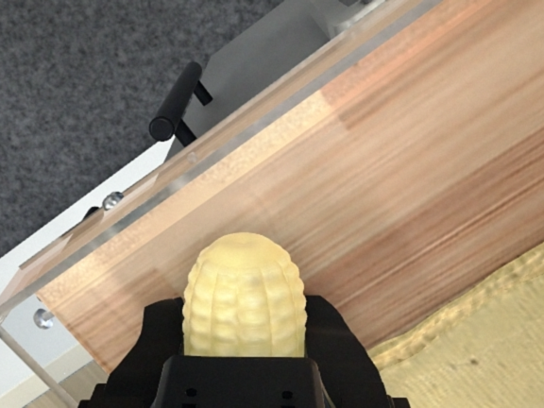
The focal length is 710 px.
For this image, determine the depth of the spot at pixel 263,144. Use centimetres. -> 20.1
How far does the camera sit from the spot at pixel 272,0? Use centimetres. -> 76.6
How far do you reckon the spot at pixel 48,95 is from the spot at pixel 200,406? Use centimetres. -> 73.9
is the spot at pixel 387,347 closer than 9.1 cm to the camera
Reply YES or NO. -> NO
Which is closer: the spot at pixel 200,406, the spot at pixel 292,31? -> spot at pixel 200,406
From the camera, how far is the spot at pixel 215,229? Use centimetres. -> 20.9
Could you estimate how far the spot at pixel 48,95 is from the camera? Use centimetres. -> 79.7
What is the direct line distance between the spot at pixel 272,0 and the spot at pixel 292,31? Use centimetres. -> 29.6
